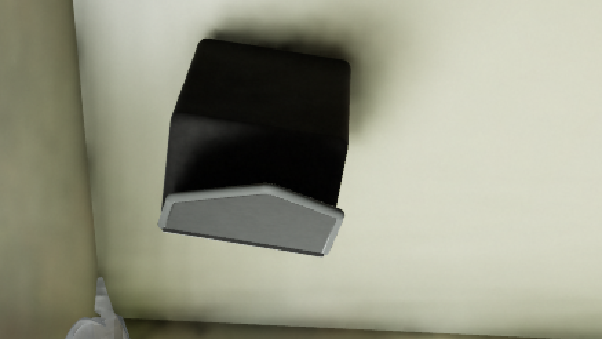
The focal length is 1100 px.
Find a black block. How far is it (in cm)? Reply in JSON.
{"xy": [254, 145], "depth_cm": 37.2}
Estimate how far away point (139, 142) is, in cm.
46.2
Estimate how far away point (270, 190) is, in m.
0.32
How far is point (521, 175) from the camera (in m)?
0.45
